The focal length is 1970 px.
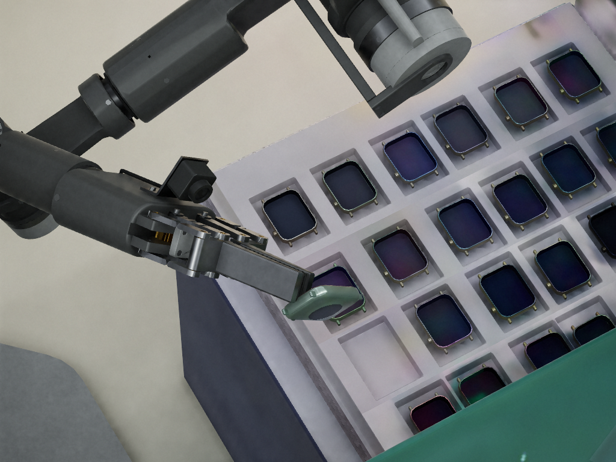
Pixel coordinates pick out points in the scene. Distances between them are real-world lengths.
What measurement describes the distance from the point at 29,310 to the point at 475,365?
0.673 metres

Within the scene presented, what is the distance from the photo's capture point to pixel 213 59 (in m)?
1.530

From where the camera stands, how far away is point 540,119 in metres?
1.831

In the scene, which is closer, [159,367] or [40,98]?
[159,367]

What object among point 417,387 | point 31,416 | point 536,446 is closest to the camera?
point 536,446

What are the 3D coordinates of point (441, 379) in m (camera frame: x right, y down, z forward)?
(0.115, 0.128, 1.696)

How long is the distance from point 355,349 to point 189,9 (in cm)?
35.9

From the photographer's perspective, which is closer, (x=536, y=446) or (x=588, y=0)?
(x=536, y=446)

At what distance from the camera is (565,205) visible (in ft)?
5.869

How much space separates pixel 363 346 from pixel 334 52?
0.319 m

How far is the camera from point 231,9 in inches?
59.90

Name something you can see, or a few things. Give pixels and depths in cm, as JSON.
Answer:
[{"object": "watch case", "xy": [326, 296], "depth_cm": 130.6}]

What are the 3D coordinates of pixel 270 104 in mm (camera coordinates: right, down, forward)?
(-45, -150, 2337)

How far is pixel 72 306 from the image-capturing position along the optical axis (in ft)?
7.239

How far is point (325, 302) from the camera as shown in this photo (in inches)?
51.67

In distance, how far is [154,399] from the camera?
2.156m

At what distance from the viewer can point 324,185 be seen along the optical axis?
178.3cm

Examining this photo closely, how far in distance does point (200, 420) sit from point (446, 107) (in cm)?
51.2
